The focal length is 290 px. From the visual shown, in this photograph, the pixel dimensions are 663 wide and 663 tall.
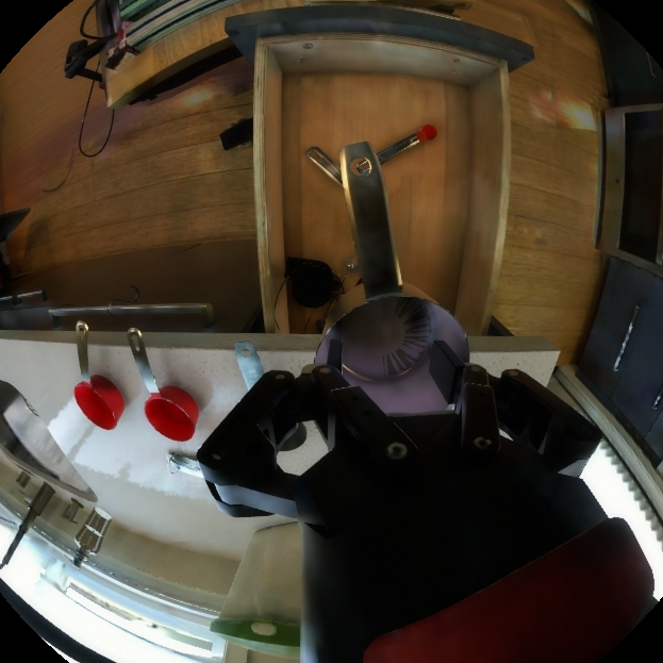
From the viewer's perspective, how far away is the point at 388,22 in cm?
15.5

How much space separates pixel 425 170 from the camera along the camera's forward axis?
31.5cm

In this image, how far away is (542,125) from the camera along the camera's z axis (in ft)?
2.625

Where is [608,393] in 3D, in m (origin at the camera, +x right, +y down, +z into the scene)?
(1.389, 0.308, 0.966)

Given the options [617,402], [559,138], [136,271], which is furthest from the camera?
[617,402]

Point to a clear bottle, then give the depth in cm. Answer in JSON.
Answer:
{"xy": [93, 544], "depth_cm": 41.1}

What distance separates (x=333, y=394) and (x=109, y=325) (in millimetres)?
414

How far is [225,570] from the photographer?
1.686 ft

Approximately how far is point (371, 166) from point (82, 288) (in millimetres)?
796

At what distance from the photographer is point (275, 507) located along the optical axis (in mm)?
72

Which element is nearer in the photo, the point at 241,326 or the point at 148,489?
the point at 241,326

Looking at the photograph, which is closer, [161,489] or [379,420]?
[379,420]

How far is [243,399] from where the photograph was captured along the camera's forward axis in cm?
10.0

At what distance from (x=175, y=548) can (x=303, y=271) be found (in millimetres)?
777

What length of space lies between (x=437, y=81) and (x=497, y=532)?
1.408ft

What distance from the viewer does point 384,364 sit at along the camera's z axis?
0.647 ft

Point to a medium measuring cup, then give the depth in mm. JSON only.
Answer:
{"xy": [254, 366], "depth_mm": 231}

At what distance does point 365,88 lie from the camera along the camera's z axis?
0.269 metres

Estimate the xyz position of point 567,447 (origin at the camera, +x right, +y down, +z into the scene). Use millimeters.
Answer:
(80, 39, 70)
